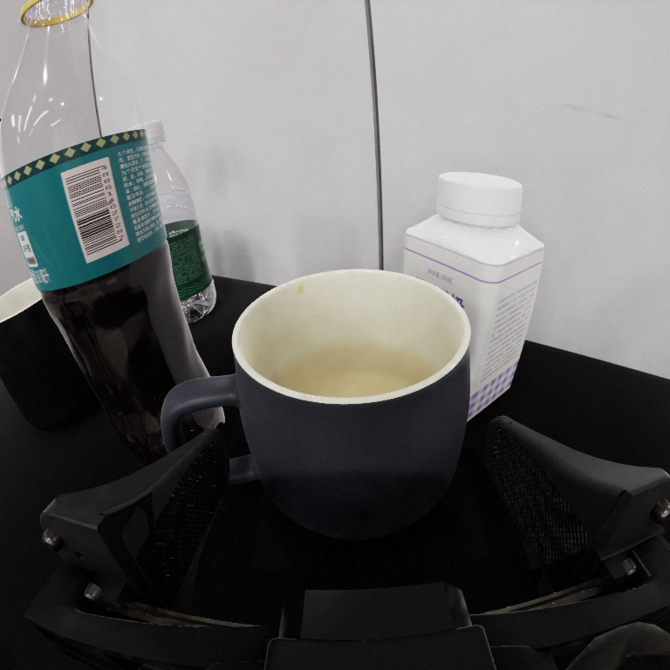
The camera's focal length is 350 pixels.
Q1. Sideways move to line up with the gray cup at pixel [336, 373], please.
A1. left: 0.8 centimeters

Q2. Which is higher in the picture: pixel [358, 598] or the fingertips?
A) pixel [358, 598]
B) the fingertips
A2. B) the fingertips

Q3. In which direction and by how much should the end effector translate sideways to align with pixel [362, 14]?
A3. right: 0.9 centimeters

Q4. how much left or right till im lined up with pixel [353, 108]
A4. right: 0.3 centimeters

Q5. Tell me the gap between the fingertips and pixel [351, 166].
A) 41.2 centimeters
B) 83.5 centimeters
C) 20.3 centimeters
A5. C) 20.3 centimeters

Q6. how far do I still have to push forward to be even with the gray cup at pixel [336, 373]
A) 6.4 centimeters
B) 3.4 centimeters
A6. A) 6.4 centimeters

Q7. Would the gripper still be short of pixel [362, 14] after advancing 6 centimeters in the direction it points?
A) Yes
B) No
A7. A) Yes

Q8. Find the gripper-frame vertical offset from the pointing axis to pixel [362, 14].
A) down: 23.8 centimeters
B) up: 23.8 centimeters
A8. B) up: 23.8 centimeters

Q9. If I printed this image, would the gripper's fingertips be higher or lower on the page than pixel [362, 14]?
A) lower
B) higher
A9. A) lower

